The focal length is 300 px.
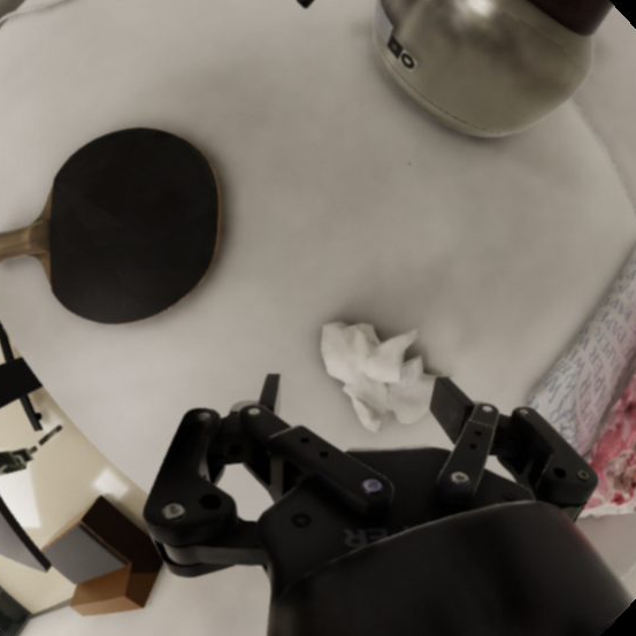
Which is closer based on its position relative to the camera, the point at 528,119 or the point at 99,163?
the point at 528,119

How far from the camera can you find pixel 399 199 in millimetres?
200

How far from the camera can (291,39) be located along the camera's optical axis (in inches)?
6.84

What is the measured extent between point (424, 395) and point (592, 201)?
0.28 m

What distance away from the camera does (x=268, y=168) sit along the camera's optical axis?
19.1cm

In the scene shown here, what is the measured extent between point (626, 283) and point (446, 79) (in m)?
0.28

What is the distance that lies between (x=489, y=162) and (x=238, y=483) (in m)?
0.34

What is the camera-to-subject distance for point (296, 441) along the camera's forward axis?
88mm

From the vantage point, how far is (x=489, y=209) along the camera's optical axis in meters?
0.20

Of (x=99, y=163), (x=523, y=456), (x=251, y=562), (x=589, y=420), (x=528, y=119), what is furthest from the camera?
(x=589, y=420)

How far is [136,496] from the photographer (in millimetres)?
1161

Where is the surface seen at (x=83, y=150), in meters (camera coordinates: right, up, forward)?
(-0.185, 0.134, 0.163)

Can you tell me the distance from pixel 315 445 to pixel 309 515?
0.077 ft

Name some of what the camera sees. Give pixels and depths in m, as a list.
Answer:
- crumpled white tissue (381, 393): 0.202 m
- black ping pong paddle (92, 225): 0.175 m

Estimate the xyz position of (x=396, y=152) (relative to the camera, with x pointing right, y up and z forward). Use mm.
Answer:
(59, 121, 195)

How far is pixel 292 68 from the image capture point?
0.18 metres

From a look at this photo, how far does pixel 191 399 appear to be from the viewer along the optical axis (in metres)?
0.21

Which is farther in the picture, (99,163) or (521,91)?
(99,163)
